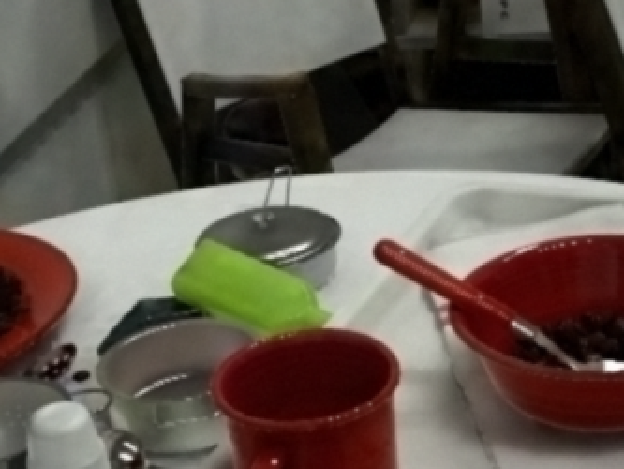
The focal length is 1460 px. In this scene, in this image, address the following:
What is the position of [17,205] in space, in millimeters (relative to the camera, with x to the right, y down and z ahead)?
(-359, -35, 1824)

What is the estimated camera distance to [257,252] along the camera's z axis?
970 mm

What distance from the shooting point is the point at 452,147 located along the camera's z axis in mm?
2108

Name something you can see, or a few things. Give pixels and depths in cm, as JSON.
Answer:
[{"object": "red mug", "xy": [306, 396], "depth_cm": 75.6}, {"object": "chair", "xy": [208, 36], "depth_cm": 211.3}]

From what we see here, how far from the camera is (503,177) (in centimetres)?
112.2

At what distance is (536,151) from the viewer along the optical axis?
199.8cm

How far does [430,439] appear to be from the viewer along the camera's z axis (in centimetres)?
78.6

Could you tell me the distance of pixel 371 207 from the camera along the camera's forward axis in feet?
3.604

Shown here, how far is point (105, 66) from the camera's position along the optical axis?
2.090m

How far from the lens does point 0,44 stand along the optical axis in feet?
5.818

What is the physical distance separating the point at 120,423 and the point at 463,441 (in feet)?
0.630

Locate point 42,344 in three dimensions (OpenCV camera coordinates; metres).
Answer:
(-0.173, 0.071, 0.958)

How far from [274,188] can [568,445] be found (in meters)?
0.455

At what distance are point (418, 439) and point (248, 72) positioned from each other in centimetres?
141.7
